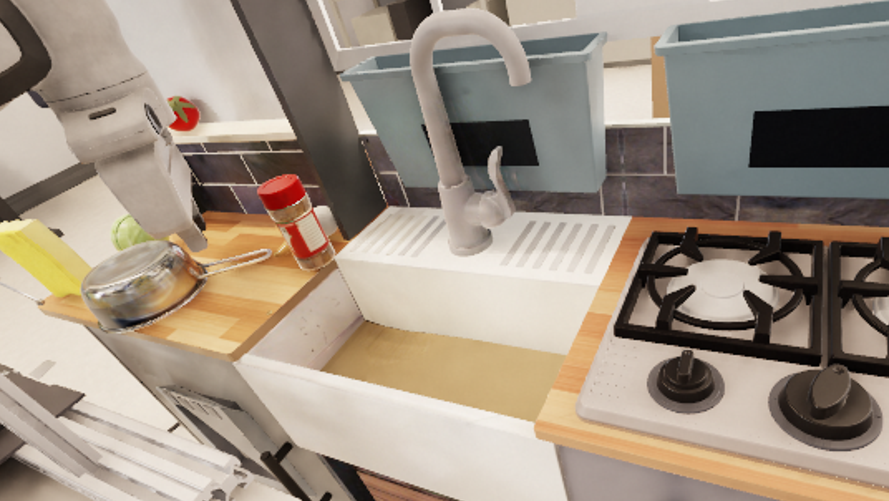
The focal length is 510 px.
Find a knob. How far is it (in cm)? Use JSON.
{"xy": [828, 392], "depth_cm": 28.8}
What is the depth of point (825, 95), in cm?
35.1
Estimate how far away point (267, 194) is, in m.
0.52
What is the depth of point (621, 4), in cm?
40.6
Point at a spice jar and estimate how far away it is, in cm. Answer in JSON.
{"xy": [299, 224], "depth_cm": 54.5}
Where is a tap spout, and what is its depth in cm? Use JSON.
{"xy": [422, 72], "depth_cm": 43.5}
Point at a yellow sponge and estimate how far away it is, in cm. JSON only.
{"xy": [35, 257], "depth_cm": 61.2}
